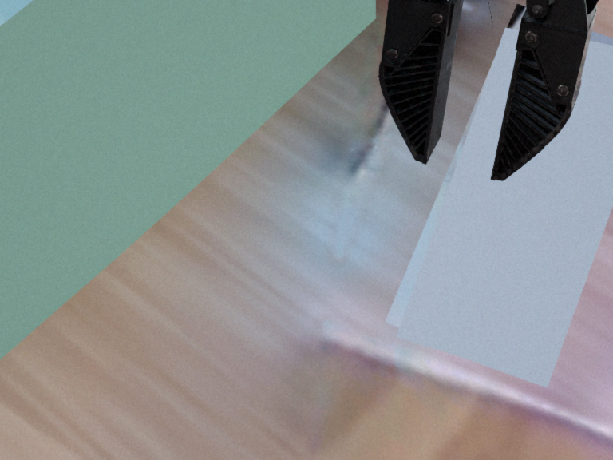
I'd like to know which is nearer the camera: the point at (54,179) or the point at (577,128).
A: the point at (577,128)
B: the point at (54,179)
B: the point at (54,179)
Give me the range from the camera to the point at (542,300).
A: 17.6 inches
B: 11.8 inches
A: 17.6 inches
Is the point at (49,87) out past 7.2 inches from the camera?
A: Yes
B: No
A: Yes
